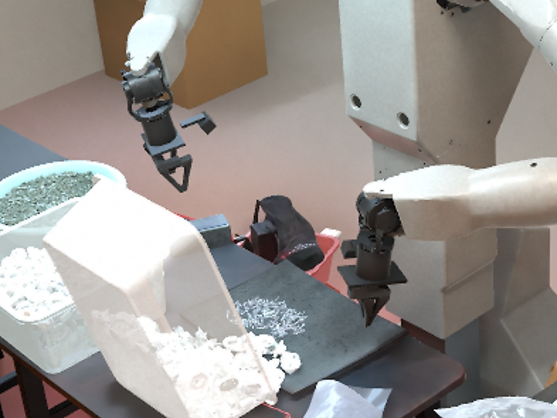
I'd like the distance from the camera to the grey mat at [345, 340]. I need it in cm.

I'd say 232 centimetres.

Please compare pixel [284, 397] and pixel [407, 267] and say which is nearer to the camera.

Pixel [284, 397] sits closer.

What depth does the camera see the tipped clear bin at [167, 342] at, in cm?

Somewhere near 200 centimetres.

